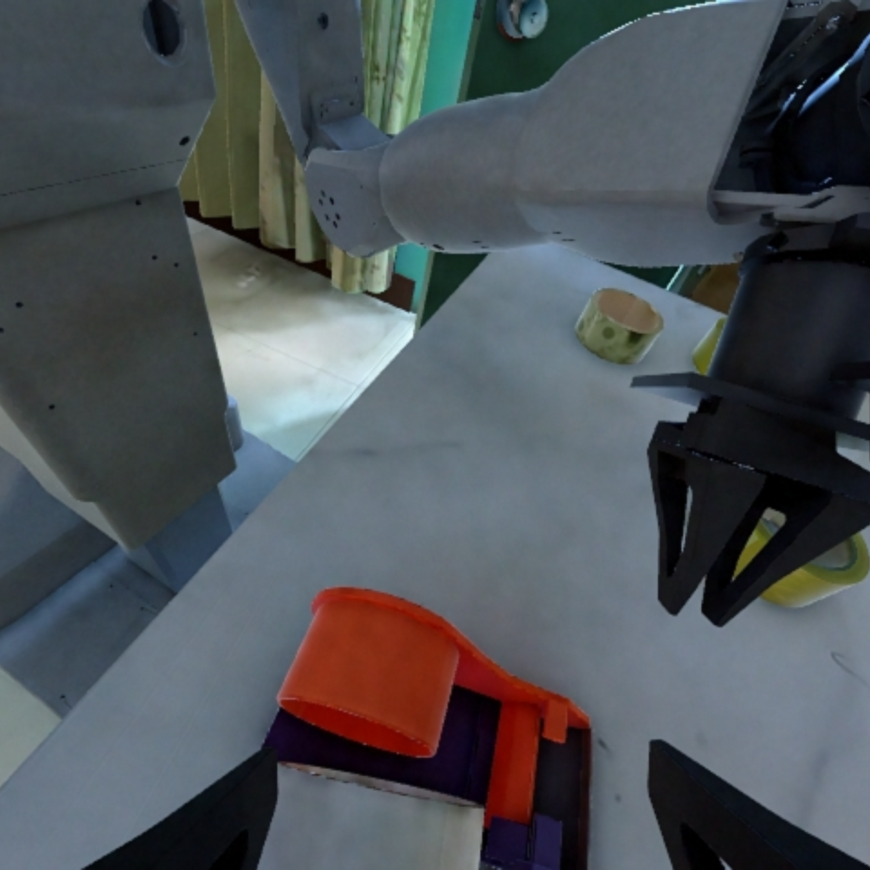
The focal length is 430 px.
Q: Width of the pale green tape roll at (633,319) please. Give it in cm. Roughly is fine.
A: ~9 cm
